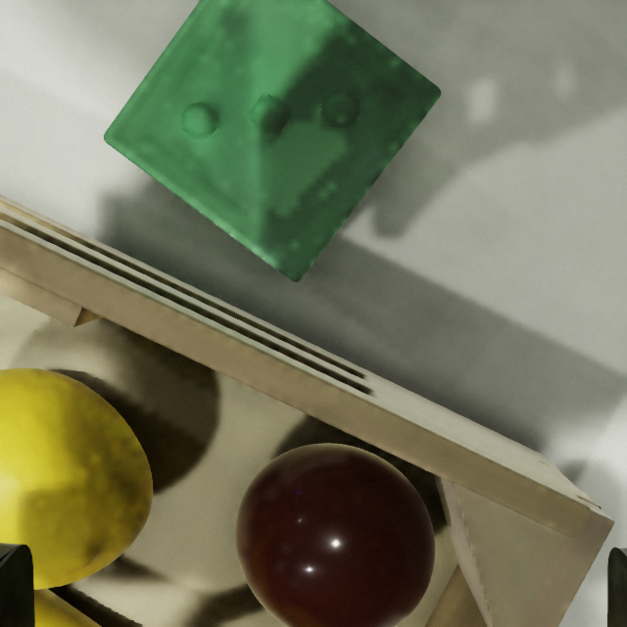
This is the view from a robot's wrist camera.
Operator: Check: the dark plum seen at column 301, row 544 nearer than 20 inches to camera? (yes/no)
Robot: Yes
Operator: Estimate the distance that separates the point at column 274, row 135 and the dark plum seen at column 301, row 544. Give it in inches.
Robot: Best guess: 3.8 inches.
Operator: Estimate the distance between the camera and the point at column 49, row 158. Give it in inches.
Robot: The depth is 8.0 inches.
Operator: farther from camera: the green cube seen at column 255, row 115 than the point at column 471, row 86? (yes/no)
Robot: No
Operator: Are the camera and the point at column 274, row 135 more than 4 inches apart? (yes/no)
Robot: Yes
Operator: Okay, the point at column 261, row 139 versus the point at column 410, row 409: which one's closer to the camera?
Robot: The point at column 261, row 139, by the look of it.
Operator: Is it more than 5 inches from the camera to the point at column 594, row 340? (yes/no)
Robot: Yes
